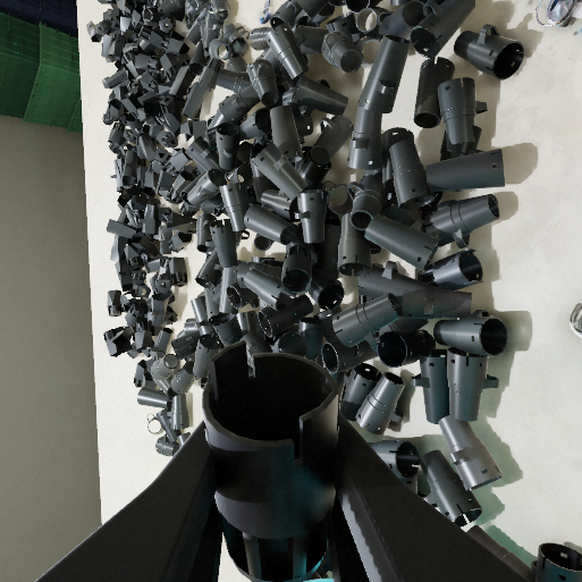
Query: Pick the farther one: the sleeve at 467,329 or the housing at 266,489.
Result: The sleeve, by depth.
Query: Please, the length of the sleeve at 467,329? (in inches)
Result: I'd say 1.9 inches.
